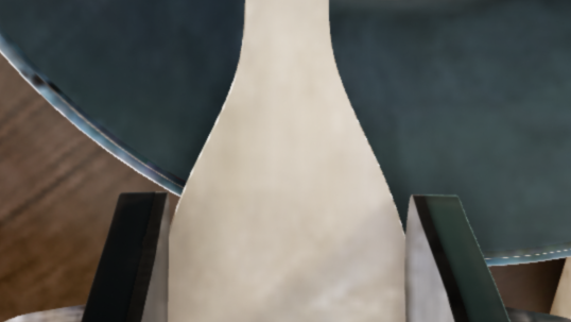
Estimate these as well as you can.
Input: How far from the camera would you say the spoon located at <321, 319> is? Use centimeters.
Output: 13.4 centimeters
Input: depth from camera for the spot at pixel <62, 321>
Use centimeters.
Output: 10.3 centimeters
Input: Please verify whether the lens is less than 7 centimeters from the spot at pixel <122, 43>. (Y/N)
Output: N
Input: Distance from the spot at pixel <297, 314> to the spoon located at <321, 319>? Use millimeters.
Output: 4 millimeters
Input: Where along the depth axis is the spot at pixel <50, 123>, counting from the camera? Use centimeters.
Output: 20.4 centimeters
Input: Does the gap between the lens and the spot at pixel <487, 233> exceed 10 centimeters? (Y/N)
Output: Y
